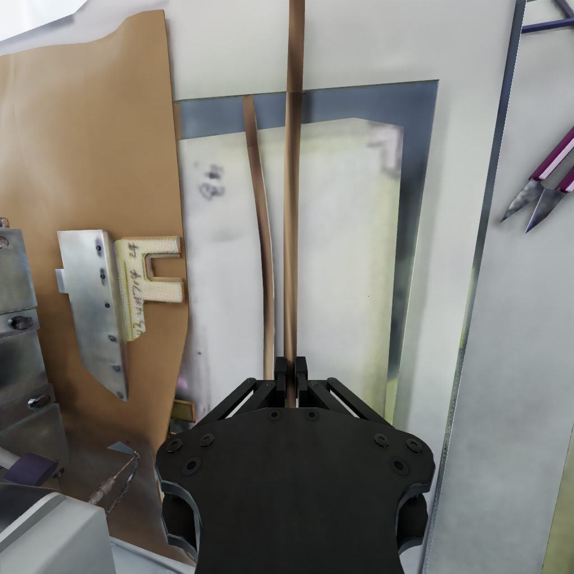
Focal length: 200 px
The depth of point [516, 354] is 15.3cm.
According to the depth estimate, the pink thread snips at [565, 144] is 12.1cm from the camera.
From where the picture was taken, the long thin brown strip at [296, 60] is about 10.5cm away.
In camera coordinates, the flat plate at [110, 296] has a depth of 17.8cm.
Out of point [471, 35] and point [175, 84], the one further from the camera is point [175, 84].
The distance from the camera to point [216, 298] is 17.3cm.
